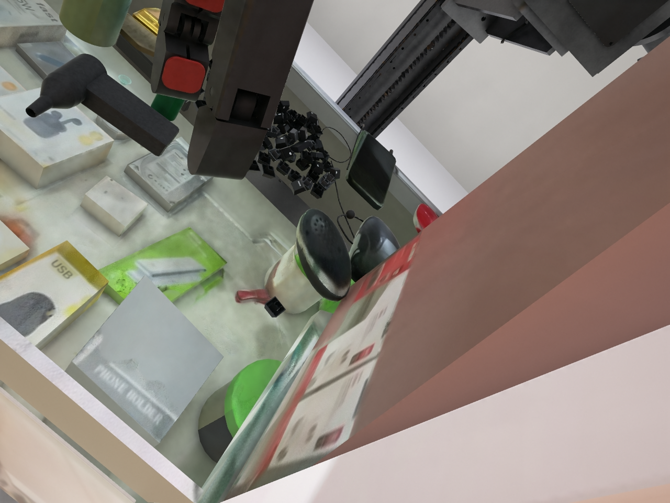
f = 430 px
the black electric blower located at (90, 76) observed depth: 0.420 m
the spot at (616, 141) compared to the black smartphone located at (375, 176), nearer: The spot at (616, 141)
line length the black smartphone located at (375, 176) to the black electric blower located at (90, 76): 0.434 m
estimated 3D distance, the spot at (546, 11) to the spot at (600, 167): 0.644 m
